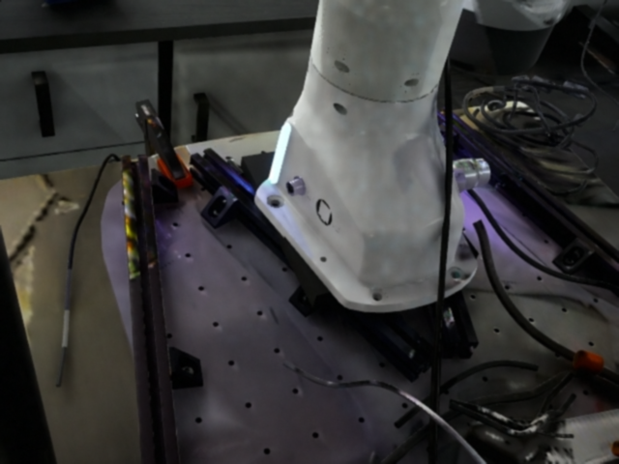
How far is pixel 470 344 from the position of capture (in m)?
0.589

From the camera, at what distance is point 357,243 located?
572 mm

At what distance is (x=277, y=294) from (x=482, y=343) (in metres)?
0.188

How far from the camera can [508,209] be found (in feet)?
2.477

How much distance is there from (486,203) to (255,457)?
15.28 inches

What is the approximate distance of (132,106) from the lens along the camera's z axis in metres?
0.934

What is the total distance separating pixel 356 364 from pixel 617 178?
1.777 meters

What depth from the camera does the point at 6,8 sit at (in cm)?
83.4

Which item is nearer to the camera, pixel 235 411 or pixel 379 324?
pixel 235 411

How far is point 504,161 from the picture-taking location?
770 mm

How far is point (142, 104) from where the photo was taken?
72.6 centimetres

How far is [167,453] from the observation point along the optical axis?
0.479 meters

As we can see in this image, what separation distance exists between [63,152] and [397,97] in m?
0.568

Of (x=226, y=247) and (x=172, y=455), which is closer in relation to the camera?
(x=172, y=455)

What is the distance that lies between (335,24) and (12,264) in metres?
0.348

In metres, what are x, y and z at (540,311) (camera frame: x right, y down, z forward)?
(0.218, 0.075, 0.660)

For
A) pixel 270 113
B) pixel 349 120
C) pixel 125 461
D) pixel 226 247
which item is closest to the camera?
pixel 125 461

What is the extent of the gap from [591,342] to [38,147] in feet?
2.333

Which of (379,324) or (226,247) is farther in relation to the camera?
(226,247)

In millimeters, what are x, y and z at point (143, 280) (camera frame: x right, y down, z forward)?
(-140, 41, 588)

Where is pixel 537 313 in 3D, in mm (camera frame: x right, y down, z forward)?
(214, 77, 657)

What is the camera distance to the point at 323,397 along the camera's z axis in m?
0.559

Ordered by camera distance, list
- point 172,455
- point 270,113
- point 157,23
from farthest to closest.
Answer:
point 270,113 > point 157,23 > point 172,455
